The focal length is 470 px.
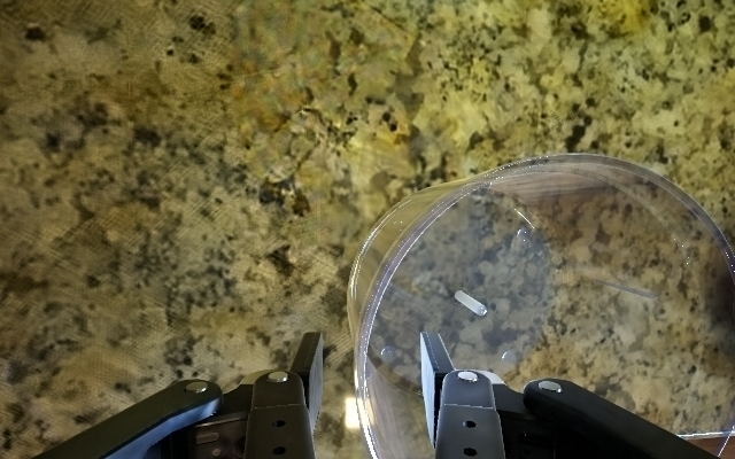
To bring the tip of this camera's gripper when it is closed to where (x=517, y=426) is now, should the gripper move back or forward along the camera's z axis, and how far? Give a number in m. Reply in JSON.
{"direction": "back", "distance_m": 0.055}

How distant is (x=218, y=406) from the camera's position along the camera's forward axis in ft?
0.36

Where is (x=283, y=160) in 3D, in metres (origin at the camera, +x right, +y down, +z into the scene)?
(-0.042, -0.034, 0.234)

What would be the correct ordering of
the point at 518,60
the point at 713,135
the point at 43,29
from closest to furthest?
the point at 43,29 < the point at 518,60 < the point at 713,135

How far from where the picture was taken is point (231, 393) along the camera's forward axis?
0.396 ft

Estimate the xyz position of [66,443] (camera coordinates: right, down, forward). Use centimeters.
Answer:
(-5.6, 4.0, 8.9)

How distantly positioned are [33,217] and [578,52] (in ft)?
0.93

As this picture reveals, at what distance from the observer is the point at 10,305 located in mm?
221

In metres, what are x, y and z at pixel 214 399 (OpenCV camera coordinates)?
(-0.035, 0.039, 0.109)

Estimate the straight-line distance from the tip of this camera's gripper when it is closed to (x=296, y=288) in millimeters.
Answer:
87

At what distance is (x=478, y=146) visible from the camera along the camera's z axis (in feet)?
0.81

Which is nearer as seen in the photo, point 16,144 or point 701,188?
point 16,144

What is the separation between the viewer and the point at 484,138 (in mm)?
249

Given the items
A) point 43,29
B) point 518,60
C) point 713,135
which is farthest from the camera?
point 713,135

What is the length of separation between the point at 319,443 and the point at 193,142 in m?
0.17

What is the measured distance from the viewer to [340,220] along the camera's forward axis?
0.791ft

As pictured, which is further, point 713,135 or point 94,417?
point 713,135

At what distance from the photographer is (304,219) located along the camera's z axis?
0.24 meters

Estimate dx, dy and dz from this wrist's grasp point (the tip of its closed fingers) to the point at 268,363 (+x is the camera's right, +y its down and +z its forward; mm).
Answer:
(-52, 23, 78)

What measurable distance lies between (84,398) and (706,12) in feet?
1.26

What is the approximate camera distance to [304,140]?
23.4cm

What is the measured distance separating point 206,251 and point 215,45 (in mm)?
98

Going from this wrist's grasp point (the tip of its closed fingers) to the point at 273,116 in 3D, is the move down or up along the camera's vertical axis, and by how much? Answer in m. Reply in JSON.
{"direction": "up", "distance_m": 0.101}

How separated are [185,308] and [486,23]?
208mm

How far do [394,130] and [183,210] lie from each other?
0.365 ft

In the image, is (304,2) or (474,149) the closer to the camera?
(304,2)

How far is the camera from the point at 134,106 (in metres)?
0.22
